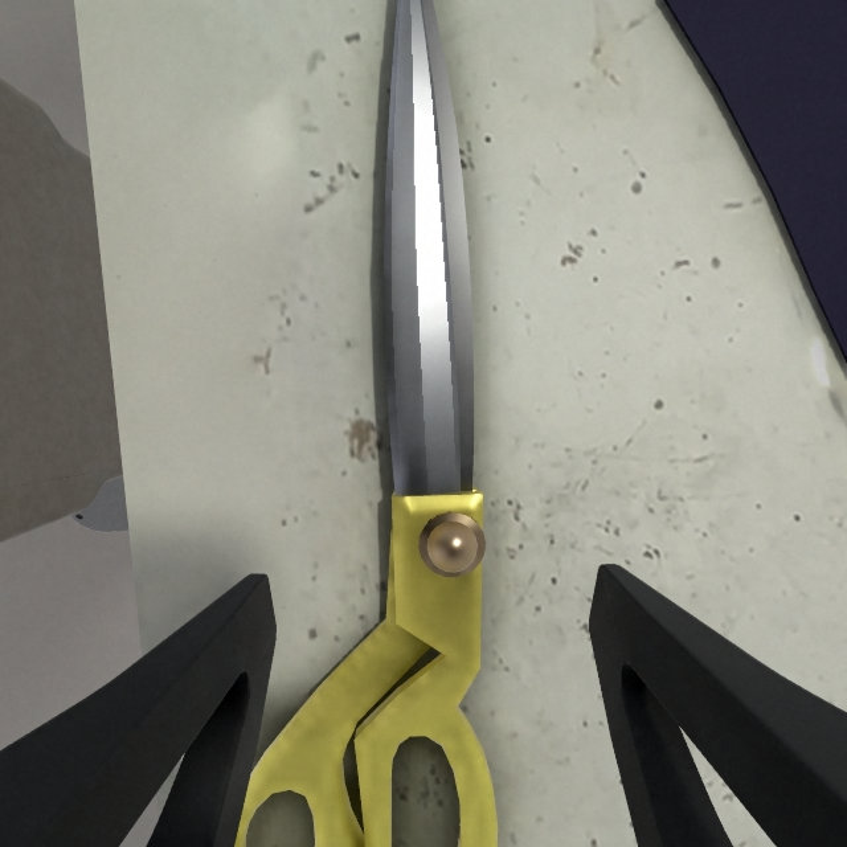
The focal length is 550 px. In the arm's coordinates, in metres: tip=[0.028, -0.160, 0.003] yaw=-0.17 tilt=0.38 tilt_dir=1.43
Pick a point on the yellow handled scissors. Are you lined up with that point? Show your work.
Yellow handled scissors: at (434, 246)
Going straight down, the gripper lands at: (430, 527)
Offset right in the image ≈ 0.000 m
Offset up in the image ≈ 0.068 m
Image right, in the arm's axes = (cos(yaw), sin(yaw)) = (cos(-0.17), sin(-0.17)) = (0.986, -0.169)
Image up, in the arm's axes = (-sin(yaw), cos(yaw)) = (0.169, 0.986)
Move = offset right × image right + offset up × image up = 0.000 × (0.986, -0.169) + 0.068 × (0.169, 0.986) = (0.011, 0.067) m
Target = tip + move = (0.028, -0.160) + (0.011, 0.067) = (0.039, -0.093) m
Length of the move = √(0.011² + 0.067²) = 0.068 m
Lined up (within 0.02 m)? 0.068 ≥ 0.02, so no
